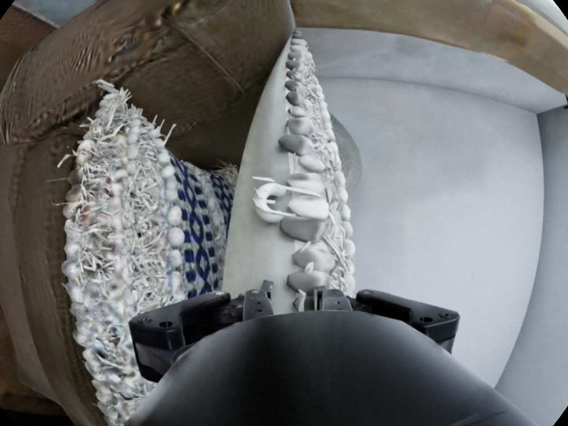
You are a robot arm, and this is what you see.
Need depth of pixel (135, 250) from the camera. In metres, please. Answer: About 0.165 m
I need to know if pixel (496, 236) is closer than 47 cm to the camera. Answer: Nope
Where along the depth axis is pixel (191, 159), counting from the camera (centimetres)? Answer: About 52.9 cm
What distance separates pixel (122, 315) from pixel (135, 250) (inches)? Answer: About 2.3 in
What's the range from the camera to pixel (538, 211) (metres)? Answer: About 0.937 m
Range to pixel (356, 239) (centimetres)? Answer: About 110.6 cm
